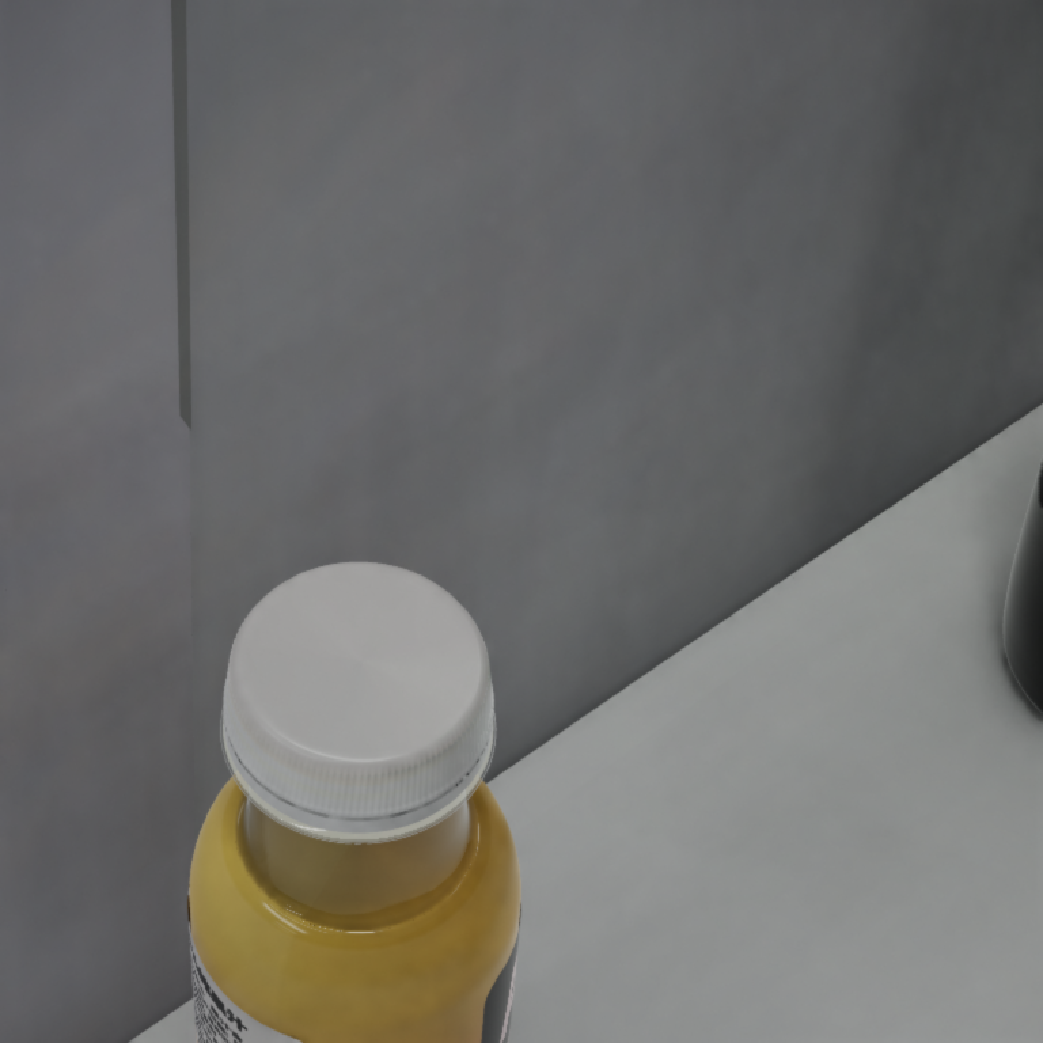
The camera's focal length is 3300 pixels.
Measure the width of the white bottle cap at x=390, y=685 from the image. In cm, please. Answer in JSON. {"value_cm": 3.9}
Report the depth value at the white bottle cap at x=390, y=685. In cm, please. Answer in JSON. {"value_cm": 47.1}
